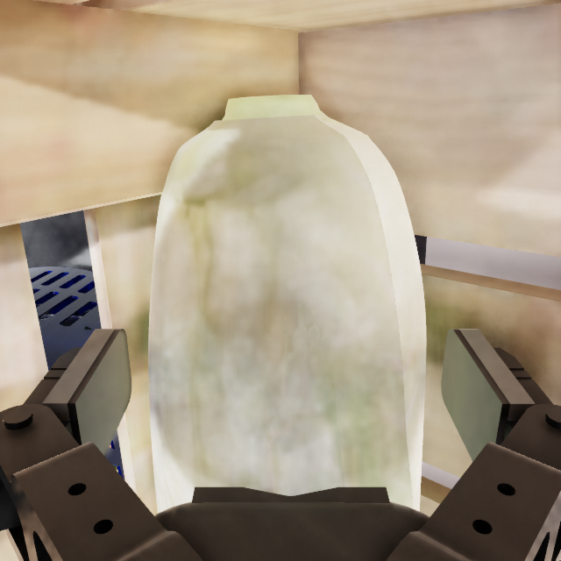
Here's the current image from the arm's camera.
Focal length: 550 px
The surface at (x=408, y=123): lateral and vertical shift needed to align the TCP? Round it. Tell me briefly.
Move the gripper 3 cm right and 6 cm up.
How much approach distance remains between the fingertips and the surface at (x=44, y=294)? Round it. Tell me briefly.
About 26 cm.
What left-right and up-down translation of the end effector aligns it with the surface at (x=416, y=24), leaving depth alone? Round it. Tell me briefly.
Move 3 cm right and 8 cm up.
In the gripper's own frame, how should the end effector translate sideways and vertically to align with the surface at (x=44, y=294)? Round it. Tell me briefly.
You'd move 19 cm left and 9 cm down.
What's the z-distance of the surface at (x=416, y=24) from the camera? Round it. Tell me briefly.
It's roughly 14 cm from the lens.
